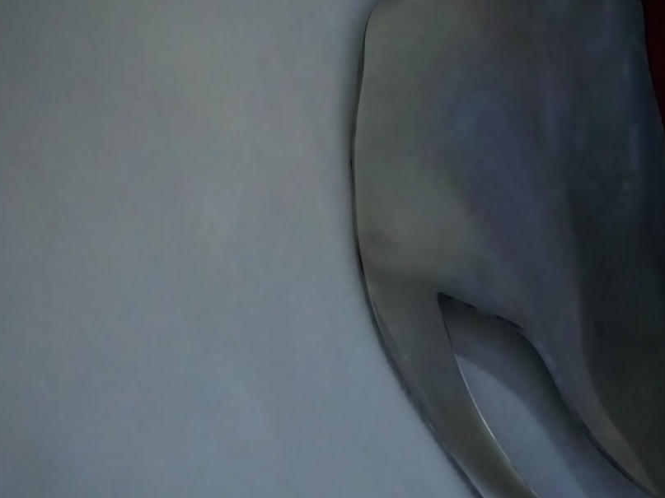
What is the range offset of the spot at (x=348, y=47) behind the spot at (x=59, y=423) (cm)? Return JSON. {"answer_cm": 10.2}
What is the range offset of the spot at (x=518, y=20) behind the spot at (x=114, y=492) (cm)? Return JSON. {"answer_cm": 10.9}
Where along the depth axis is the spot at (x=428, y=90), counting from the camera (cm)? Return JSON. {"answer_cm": 34.2}
